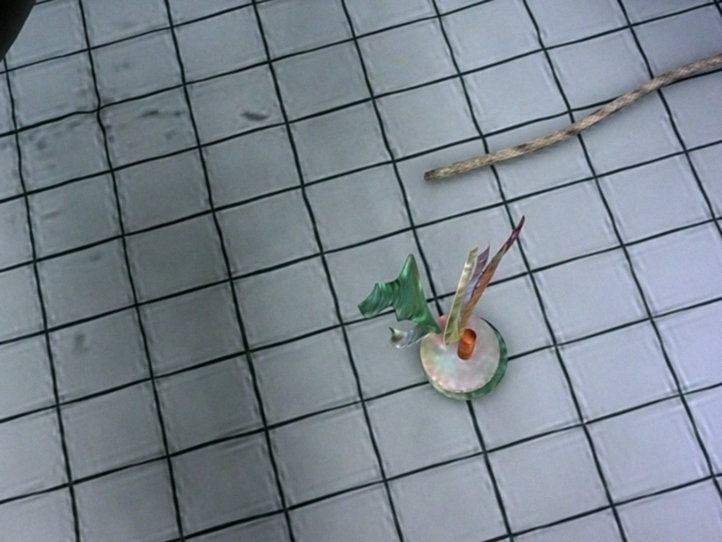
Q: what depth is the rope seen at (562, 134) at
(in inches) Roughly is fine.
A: roughly 16 in
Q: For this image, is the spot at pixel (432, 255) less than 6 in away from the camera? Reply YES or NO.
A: NO
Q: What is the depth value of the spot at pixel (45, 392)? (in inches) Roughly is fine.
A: roughly 16 in
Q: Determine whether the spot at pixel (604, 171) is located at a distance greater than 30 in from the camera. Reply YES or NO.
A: NO
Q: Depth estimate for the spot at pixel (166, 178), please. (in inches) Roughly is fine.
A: roughly 17 in
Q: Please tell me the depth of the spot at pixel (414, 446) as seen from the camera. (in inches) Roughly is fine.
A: roughly 15 in
